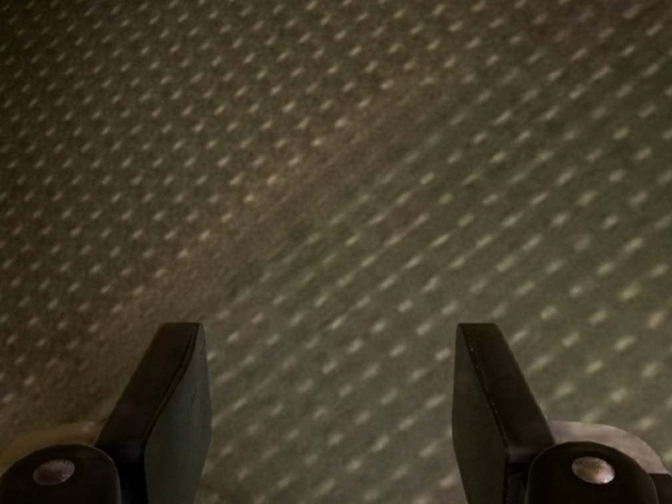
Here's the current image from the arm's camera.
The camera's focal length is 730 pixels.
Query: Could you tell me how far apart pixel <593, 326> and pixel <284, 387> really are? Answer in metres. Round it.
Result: 0.25
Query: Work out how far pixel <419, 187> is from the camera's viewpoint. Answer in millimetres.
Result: 618
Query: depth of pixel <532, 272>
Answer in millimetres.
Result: 565
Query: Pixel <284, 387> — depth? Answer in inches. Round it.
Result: 24
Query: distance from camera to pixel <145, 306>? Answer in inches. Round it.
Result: 27
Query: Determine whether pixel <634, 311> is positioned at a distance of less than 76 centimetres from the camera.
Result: yep
